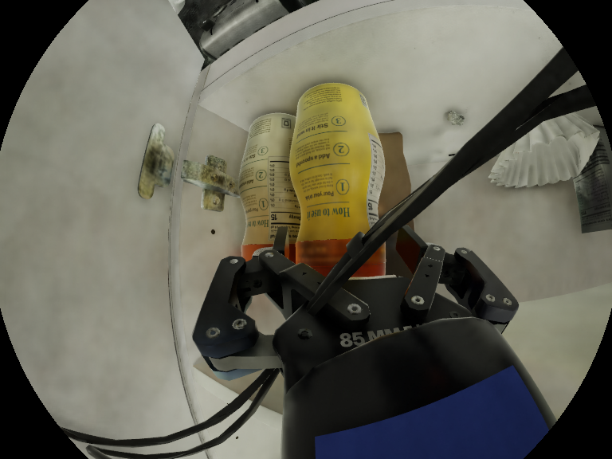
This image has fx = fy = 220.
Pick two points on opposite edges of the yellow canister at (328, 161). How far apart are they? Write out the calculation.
Actual size ≈ 7.6 cm
Edges: (289, 164), (384, 157)
Size in the image = √((384 - 289)² + (164 - 157)²) = 95 px
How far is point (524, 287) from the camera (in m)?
0.223
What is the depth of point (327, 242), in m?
0.145
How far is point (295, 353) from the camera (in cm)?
6.1
